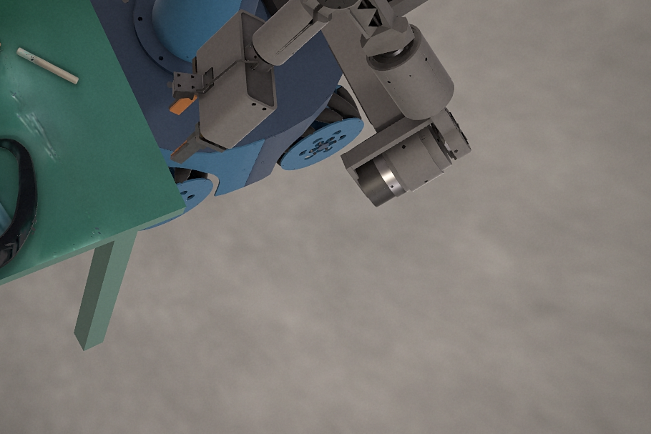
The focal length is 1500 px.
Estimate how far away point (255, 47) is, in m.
1.67
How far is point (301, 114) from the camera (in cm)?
275.9
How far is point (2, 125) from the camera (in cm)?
215.5
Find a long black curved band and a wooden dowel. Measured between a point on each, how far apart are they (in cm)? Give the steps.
Long black curved band: at (20, 233), depth ≈ 207.0 cm
Wooden dowel: at (32, 57), depth ≈ 219.5 cm
Offset in the image plane ≈ 25.7 cm
Depth offset = 219.5 − 207.0 = 12.5 cm
Straight-line distance = √(offset in the image plane² + depth offset²) = √(25.7² + 12.5²) = 28.6 cm
